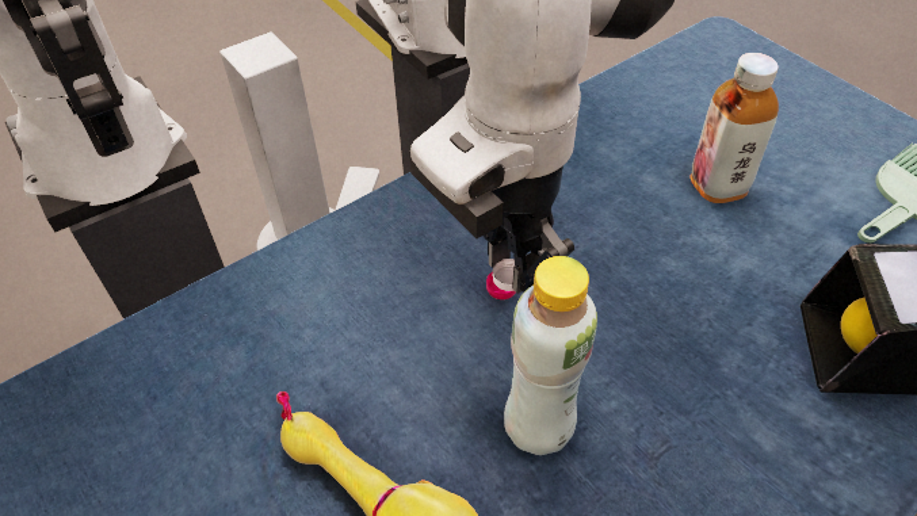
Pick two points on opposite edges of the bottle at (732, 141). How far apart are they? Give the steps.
Actual span ≈ 7.1 cm
Edges: (701, 131), (763, 152)
Span in pixels = sqrt((763 - 701)^2 + (152 - 131)^2) = 65 px
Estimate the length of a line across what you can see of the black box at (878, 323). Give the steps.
Actual span ≈ 14.2 cm
Edges: (878, 244), (878, 393)
Span in pixels = 393 - 244 = 149 px
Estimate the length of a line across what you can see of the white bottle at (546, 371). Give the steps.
Actual span ≈ 5.5 cm
Edges: (513, 367), (581, 377)
Span in pixels = sqrt((581 - 513)^2 + (377 - 367)^2) = 69 px
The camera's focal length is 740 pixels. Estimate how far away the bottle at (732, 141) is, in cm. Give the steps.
Distance = focal length * actual span / span in pixels = 740 * 7.1 / 65 = 80.8 cm
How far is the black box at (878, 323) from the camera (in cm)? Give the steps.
Distance = focal length * actual span / span in pixels = 740 * 14.2 / 149 = 70.5 cm
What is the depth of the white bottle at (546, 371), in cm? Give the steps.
Distance = focal length * actual span / span in pixels = 740 * 5.5 / 69 = 59.0 cm
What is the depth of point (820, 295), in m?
0.77
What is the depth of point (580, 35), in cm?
49.7
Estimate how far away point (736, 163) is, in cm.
82.7
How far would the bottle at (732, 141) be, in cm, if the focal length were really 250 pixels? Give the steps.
Distance = focal length * actual span / span in pixels = 250 * 7.1 / 65 = 27.3 cm
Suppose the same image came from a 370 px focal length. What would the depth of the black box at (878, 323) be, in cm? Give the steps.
Distance = focal length * actual span / span in pixels = 370 * 14.2 / 149 = 35.3 cm
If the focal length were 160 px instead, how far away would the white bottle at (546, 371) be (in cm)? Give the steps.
Distance = focal length * actual span / span in pixels = 160 * 5.5 / 69 = 12.8 cm
